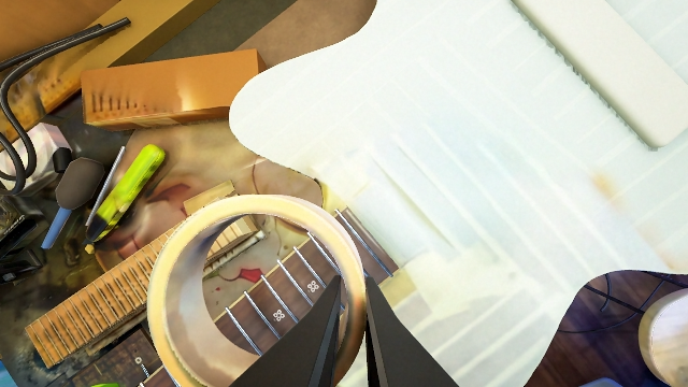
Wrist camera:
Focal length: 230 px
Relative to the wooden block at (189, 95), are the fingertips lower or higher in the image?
lower

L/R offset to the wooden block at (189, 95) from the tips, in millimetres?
left 184 mm

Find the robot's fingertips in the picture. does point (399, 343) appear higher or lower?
lower

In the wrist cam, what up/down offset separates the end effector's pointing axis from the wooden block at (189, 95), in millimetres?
up 84 mm

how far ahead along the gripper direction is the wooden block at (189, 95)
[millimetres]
177 mm

